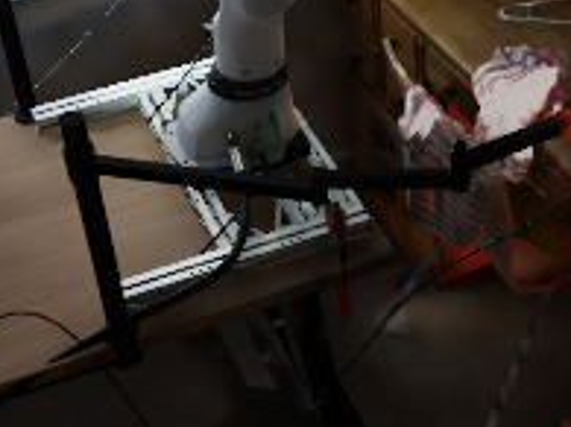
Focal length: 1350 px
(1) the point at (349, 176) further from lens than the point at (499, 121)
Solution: No
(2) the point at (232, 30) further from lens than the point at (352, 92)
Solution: No
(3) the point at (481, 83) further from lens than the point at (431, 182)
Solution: Yes
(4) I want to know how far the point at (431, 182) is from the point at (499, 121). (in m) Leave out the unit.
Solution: 0.69
